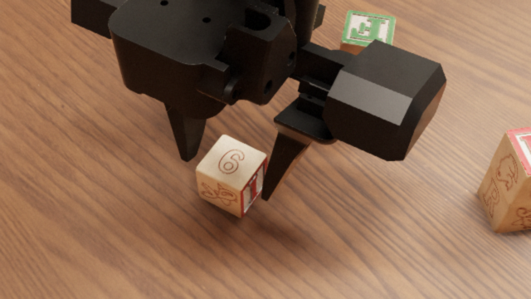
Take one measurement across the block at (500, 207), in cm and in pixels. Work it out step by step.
True size ≈ 3.5 cm
Endpoints: (479, 186), (524, 230)
Size in pixels = √((524 - 479)² + (230 - 186)²) = 63 px
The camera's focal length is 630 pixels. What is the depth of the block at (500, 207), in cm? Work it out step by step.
Distance = focal length × true size / size in pixels = 630 × 3.5 / 63 = 35.0 cm
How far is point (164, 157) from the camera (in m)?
0.394
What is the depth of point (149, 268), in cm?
34.8
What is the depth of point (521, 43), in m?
0.456
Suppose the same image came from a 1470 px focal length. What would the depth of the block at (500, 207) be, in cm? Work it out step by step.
Distance = focal length × true size / size in pixels = 1470 × 3.5 / 63 = 81.7 cm
